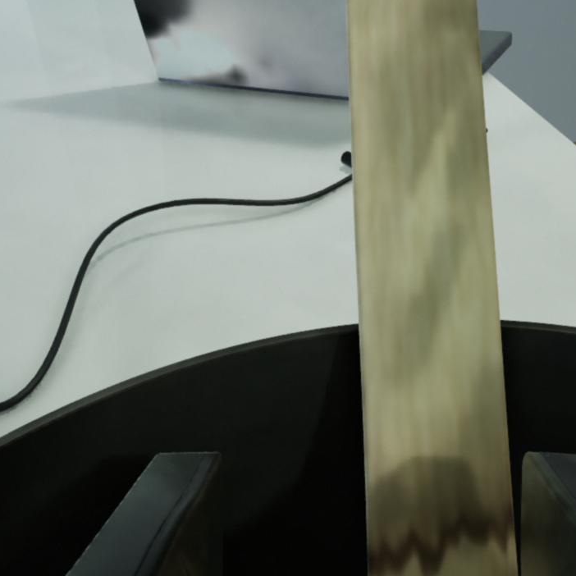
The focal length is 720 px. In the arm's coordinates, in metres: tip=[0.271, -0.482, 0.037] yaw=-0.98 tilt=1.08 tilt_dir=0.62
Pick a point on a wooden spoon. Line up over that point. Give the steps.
Wooden spoon: at (416, 203)
Going straight down, the gripper lands: below the picture
Error right in the picture ≈ 0.010 m
Error up in the picture ≈ 0.047 m
Picture right, in the arm's axes = (cos(yaw), sin(yaw)) = (cos(-0.98), sin(-0.98)) = (0.557, -0.830)
Picture up, in the arm's axes = (-sin(yaw), cos(yaw)) = (0.830, 0.557)
Move = error right × picture right + error up × picture up = 0.010 × (0.557, -0.830) + 0.047 × (0.830, 0.557) = (0.045, 0.018) m
Target = tip + move = (0.271, -0.482) + (0.045, 0.018) = (0.316, -0.464) m
Distance to move = √(0.045² + 0.018²) = 0.048 m
Lined up already (within 0.02 m)? 0.048 ≥ 0.02, so no
